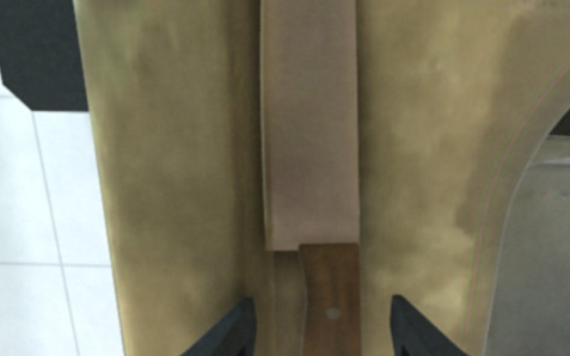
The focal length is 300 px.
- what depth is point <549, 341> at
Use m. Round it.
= 0.28
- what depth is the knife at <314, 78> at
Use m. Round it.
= 0.10
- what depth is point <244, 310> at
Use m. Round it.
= 0.09
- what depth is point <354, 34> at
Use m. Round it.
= 0.09
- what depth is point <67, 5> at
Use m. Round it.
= 0.78
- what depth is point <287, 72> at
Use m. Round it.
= 0.10
